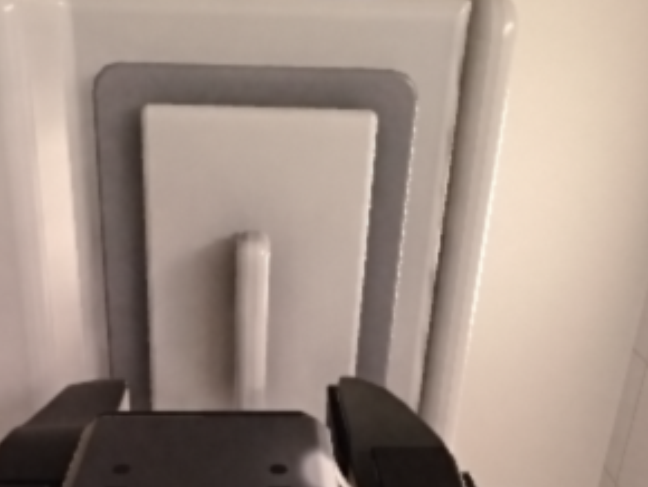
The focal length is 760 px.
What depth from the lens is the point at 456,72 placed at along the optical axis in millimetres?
164

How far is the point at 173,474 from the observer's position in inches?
2.96

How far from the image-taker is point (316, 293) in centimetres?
16.9

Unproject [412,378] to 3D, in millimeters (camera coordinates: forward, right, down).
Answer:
(185, 21, 33)

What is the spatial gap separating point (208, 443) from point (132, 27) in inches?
4.04

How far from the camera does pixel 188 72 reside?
0.157 meters

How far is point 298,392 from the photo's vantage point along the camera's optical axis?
0.578 feet

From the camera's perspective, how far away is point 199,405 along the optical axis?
0.176m

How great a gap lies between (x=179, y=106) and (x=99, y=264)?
0.042 m

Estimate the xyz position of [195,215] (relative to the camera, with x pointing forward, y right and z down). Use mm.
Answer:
(161, -27, -6)

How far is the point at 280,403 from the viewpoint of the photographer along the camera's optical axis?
17.7 cm

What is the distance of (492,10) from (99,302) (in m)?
0.105

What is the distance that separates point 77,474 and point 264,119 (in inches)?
3.78

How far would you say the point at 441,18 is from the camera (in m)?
0.160

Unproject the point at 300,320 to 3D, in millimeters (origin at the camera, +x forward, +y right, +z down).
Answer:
(171, -6, 17)

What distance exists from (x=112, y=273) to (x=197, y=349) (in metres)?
0.026

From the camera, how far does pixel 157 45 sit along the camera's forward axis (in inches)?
6.20
